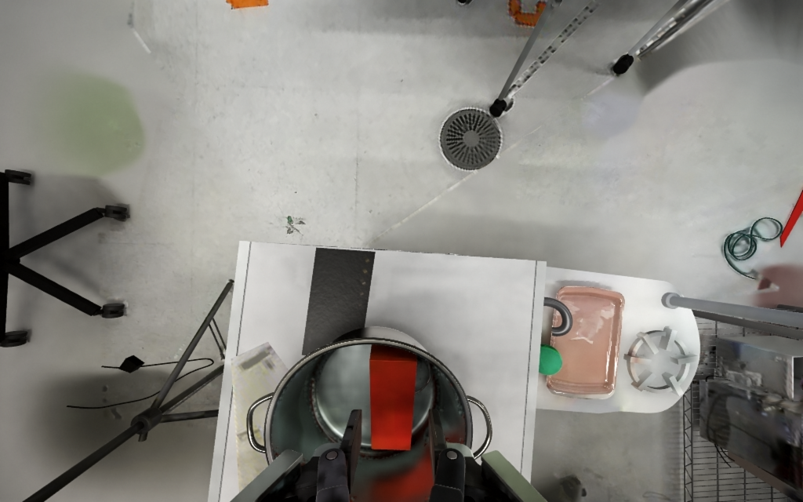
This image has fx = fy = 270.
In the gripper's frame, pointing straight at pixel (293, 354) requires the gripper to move up.
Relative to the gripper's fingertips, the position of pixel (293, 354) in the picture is higher.
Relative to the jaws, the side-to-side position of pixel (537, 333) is 11.5 cm to the right.
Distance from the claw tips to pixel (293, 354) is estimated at 9.4 cm.
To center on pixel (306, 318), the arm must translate left.
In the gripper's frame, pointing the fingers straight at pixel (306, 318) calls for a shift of 7.1 cm to the left and 5.8 cm up.
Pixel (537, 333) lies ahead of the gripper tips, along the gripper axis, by 4.7 cm.
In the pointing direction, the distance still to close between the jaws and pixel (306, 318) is 4.0 cm.
